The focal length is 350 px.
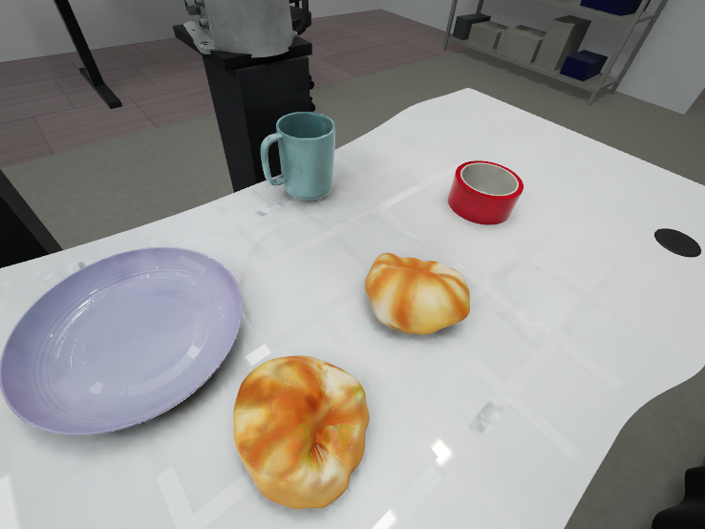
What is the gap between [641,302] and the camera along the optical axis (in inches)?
16.42

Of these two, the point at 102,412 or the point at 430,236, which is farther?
the point at 430,236

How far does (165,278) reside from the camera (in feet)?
1.300

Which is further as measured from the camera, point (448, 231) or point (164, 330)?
point (448, 231)

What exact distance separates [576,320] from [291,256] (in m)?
0.338

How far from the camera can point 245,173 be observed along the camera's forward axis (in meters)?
0.753

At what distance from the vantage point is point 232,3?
54.1 centimetres

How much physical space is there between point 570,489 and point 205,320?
1.175 ft

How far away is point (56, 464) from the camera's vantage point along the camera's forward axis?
0.273 metres

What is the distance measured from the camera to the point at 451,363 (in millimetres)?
349

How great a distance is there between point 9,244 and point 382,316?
553 millimetres

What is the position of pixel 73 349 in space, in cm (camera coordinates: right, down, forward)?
(-26.4, 8.0, 33.5)

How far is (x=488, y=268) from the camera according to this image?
0.441 meters

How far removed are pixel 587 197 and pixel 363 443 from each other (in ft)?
1.725

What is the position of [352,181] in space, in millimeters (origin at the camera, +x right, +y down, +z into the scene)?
(-1, -129, 551)

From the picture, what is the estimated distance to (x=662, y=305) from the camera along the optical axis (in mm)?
416

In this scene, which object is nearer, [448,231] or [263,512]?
[263,512]
